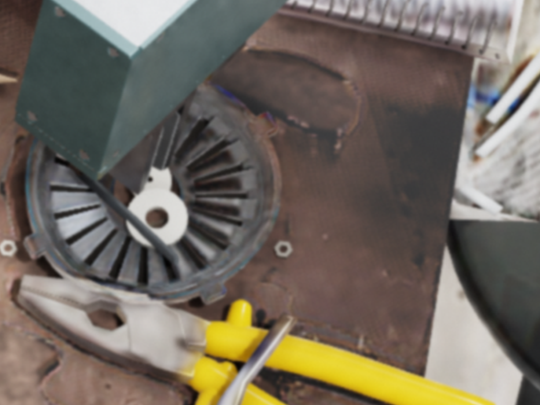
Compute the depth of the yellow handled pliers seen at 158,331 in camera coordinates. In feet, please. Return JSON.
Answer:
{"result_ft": 5.6}
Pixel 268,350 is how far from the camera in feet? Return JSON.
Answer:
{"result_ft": 5.6}
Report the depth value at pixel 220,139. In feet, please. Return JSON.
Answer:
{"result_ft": 5.8}
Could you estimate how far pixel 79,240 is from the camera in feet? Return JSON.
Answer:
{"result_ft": 5.7}
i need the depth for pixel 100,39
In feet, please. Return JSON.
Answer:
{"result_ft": 5.1}
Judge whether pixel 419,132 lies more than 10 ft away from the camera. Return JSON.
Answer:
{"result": false}
